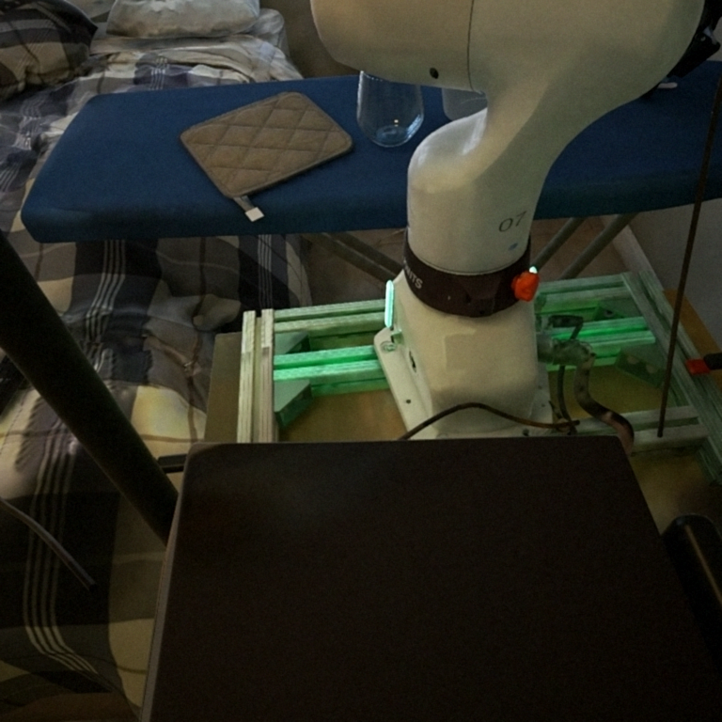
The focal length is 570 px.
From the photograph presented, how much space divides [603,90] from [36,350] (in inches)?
14.25

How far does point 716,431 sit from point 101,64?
63.28 inches

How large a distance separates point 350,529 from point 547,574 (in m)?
0.118

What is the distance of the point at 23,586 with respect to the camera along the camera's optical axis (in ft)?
2.102

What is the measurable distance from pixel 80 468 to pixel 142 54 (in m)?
1.249

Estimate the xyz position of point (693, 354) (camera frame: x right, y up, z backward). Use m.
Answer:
(0.358, 0.007, -0.611)

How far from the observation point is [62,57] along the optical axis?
1.434 m

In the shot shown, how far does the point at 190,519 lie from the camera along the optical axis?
34.7cm

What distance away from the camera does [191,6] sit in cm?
153.2

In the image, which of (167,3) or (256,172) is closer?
(256,172)

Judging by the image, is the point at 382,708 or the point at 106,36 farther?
the point at 106,36

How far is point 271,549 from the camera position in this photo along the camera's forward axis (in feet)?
1.105

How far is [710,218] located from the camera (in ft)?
4.769

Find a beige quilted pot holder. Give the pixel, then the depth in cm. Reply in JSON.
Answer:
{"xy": [282, 124], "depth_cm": 85.5}

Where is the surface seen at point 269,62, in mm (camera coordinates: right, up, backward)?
(-255, 829, -1577)

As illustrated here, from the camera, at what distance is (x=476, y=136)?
424 mm

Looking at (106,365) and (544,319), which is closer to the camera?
(544,319)

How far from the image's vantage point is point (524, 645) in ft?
1.000
